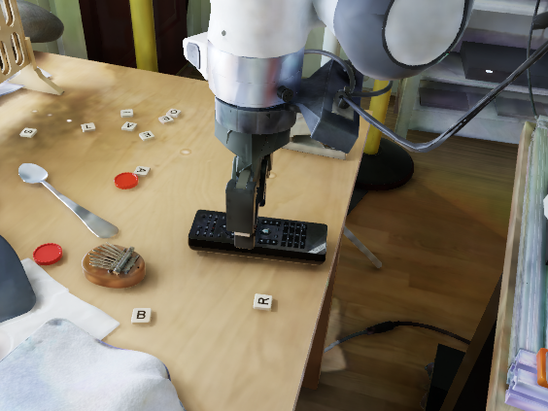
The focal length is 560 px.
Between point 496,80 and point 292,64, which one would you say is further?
point 496,80

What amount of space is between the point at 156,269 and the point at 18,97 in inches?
18.55

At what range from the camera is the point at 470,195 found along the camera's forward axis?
2.018 meters

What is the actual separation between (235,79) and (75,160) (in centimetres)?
39.4

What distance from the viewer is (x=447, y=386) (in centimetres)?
119.5

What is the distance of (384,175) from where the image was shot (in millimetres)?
2019

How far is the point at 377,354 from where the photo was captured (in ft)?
4.769

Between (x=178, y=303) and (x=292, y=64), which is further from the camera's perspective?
(x=178, y=303)

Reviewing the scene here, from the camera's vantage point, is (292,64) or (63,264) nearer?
(292,64)

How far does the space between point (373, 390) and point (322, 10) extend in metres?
1.125

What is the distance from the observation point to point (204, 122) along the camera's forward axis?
0.881 meters

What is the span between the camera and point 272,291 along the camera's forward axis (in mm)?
613

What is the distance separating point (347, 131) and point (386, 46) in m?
0.096

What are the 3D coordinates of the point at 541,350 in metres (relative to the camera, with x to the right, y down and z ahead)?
(0.240, 0.130, 0.497)

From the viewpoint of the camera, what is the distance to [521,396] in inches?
19.74

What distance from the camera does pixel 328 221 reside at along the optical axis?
28.02 inches

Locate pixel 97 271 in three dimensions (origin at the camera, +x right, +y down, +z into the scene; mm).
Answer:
(-190, 71, 598)
